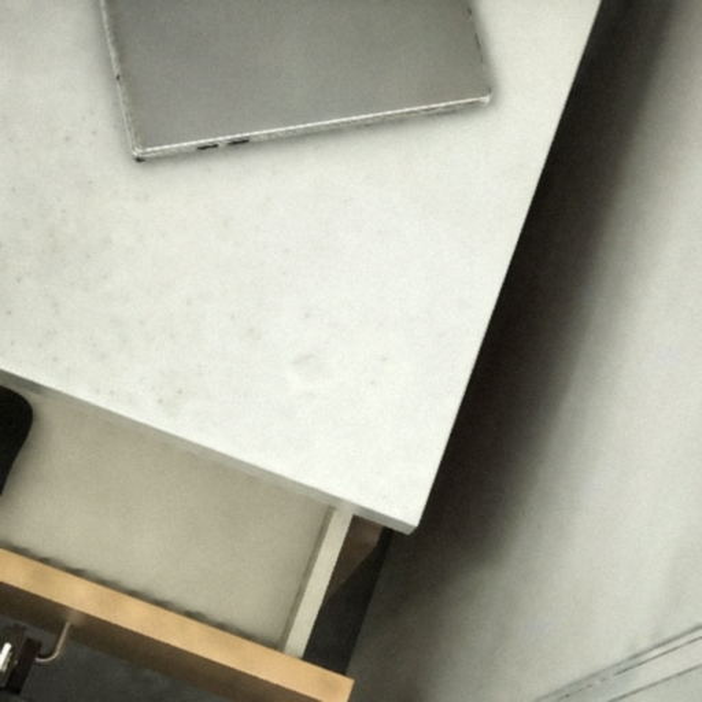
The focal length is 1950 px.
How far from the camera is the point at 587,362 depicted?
122.5cm

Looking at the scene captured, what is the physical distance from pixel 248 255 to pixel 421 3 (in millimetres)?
200

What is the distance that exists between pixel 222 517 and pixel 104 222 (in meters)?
0.237

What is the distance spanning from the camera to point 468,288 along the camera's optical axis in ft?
3.994

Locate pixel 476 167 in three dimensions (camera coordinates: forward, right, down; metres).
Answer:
(1.240, 0.080, -0.117)

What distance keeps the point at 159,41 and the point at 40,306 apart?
0.182 meters

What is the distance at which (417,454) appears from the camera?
1.184 meters

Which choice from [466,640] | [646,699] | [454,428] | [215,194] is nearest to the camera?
[646,699]

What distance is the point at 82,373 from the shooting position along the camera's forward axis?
45.98 inches

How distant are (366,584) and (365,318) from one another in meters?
0.882

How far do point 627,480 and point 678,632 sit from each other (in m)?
0.204

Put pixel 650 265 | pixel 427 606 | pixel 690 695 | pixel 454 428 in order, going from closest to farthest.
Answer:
pixel 690 695
pixel 650 265
pixel 427 606
pixel 454 428

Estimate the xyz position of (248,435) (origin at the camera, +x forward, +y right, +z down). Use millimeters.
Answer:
(1172, -62, 51)

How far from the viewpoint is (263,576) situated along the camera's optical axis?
1.313 meters

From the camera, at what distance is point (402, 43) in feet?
4.047

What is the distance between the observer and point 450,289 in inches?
47.86

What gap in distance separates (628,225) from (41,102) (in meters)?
0.384

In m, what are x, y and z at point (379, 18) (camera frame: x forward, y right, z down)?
(1.236, 0.018, -0.211)

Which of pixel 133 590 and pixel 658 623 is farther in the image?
pixel 133 590

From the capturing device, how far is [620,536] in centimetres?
94.0

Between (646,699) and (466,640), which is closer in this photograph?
(646,699)

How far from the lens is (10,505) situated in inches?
51.24

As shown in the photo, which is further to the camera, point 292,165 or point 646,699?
point 292,165
